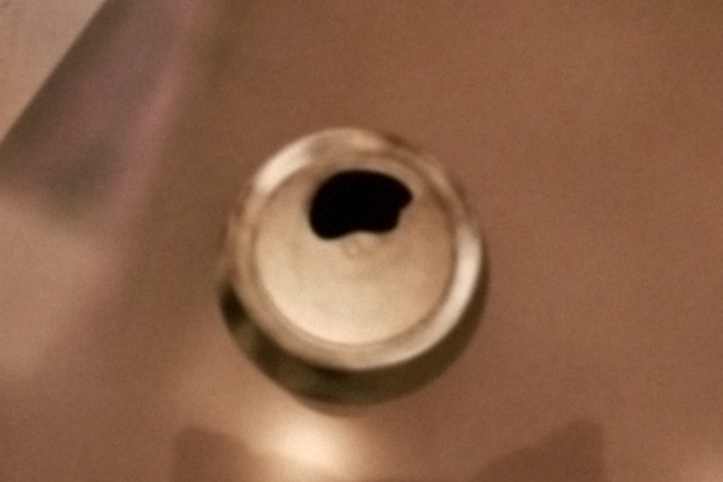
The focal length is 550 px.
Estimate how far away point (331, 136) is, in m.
0.12
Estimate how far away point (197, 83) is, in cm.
26.4
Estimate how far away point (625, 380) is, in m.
0.23
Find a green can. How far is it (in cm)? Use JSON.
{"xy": [359, 266], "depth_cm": 11.7}
